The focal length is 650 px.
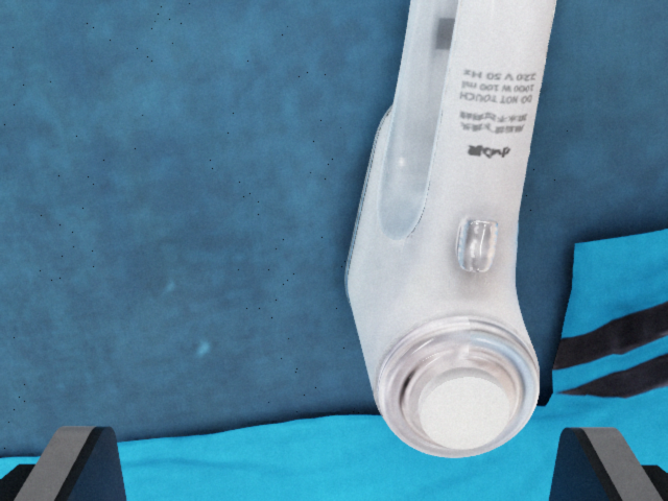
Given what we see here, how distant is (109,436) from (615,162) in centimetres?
26.2

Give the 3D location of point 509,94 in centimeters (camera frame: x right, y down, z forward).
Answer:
(5.1, -4.5, 18.9)

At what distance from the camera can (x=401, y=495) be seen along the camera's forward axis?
35.9cm

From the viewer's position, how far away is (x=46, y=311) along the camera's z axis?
0.321 m

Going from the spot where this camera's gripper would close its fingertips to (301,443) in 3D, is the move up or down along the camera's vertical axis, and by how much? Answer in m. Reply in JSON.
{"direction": "down", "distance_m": 0.070}

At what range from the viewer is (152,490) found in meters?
0.365

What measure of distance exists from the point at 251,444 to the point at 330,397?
0.051 m

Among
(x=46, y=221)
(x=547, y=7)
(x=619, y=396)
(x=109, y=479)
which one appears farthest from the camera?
(x=619, y=396)

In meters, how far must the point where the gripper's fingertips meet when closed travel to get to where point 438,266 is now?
0.128

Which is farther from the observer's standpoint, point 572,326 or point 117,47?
point 572,326

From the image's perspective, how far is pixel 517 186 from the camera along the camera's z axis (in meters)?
0.207

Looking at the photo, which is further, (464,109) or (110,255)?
(110,255)

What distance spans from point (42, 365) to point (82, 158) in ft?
0.382

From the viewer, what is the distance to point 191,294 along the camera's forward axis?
318 mm

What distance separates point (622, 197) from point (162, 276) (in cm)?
22.0

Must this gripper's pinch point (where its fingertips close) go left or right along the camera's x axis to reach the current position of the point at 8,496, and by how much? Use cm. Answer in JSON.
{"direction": "left", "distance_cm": 4.4}

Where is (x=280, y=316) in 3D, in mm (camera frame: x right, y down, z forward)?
(-27, 33, 323)

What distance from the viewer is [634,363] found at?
0.327 meters

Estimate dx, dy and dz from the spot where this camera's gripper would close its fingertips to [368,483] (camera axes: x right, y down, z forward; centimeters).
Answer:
(1.9, 9.6, 26.1)

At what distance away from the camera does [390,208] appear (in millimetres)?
249

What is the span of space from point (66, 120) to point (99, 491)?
0.750ft

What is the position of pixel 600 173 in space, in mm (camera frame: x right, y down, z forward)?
(121, -35, 294)

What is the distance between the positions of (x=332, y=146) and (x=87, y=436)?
213 millimetres

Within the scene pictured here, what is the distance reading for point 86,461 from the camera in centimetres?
8.6

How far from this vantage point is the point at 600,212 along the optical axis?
0.301 meters

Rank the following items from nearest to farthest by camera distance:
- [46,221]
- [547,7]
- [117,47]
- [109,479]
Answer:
[109,479], [547,7], [117,47], [46,221]
